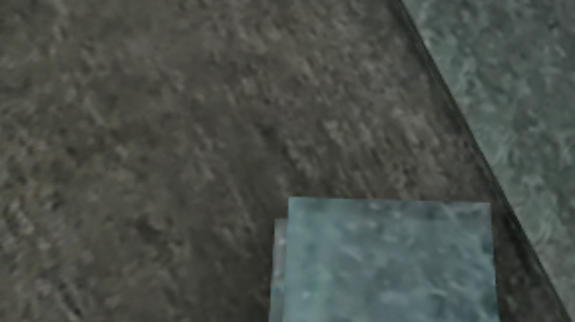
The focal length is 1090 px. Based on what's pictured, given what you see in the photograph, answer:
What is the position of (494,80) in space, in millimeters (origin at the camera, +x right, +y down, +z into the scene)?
(80, -31, 415)

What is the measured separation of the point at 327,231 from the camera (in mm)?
359

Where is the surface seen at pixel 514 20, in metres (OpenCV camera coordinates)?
(0.090, -0.056, 0.427)

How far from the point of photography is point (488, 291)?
0.347 meters

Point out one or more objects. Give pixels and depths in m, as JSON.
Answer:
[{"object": "long patterned glass strip", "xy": [480, 12], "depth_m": 0.429}]

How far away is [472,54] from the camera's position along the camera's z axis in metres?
0.420

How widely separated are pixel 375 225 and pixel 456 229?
2.7 cm

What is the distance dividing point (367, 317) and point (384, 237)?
2.8 cm

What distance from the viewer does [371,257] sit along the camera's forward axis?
0.354 metres

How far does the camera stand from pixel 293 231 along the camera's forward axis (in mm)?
359

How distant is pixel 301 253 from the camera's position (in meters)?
0.356

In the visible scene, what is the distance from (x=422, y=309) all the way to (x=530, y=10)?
0.146 meters

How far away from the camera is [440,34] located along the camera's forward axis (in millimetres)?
425

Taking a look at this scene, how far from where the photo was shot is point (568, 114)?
16.04 inches
